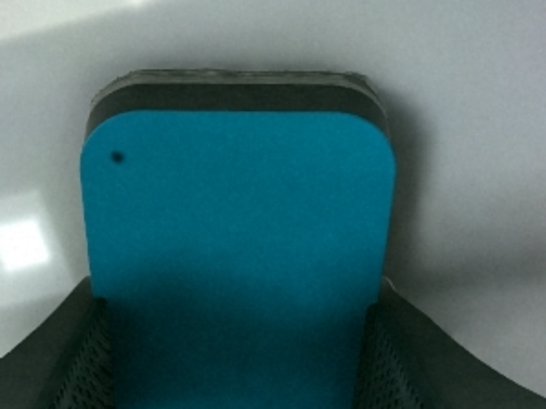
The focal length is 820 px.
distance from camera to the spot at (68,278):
15.7 centimetres
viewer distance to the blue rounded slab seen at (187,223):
13.0 centimetres
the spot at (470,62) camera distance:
14.1 centimetres
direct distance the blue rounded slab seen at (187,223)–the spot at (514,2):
6.4 centimetres
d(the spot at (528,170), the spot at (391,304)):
3.7 centimetres
